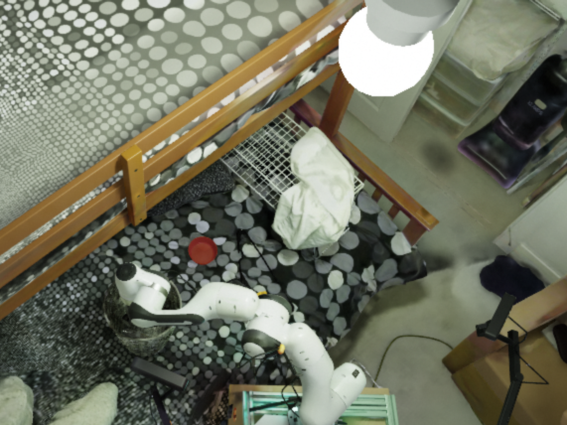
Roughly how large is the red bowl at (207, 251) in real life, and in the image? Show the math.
True span ≈ 12.0 cm
Edge pixels: (203, 236), (203, 265)
Span in pixels = 265 − 236 = 29 px
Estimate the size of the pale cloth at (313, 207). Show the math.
True span ≈ 42.2 cm
Edge pixels: (303, 249), (331, 143)
Span in pixels = √((331 − 303)² + (249 − 143)²) = 110 px
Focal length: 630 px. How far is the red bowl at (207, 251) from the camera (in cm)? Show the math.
Distance from the camera = focal length × true span ÷ span in pixels = 630 × 12.0 ÷ 29 = 260.7 cm
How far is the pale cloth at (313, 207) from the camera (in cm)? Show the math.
Distance from the camera = focal length × true span ÷ span in pixels = 630 × 42.2 ÷ 110 = 241.7 cm
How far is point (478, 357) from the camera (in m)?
2.927
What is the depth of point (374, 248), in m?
2.675
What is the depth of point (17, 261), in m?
1.620
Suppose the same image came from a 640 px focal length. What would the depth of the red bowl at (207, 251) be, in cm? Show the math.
Distance from the camera = focal length × true span ÷ span in pixels = 640 × 12.0 ÷ 29 = 264.8 cm
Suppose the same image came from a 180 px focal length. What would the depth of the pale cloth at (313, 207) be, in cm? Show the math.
Distance from the camera = focal length × true span ÷ span in pixels = 180 × 42.2 ÷ 110 = 69.1 cm
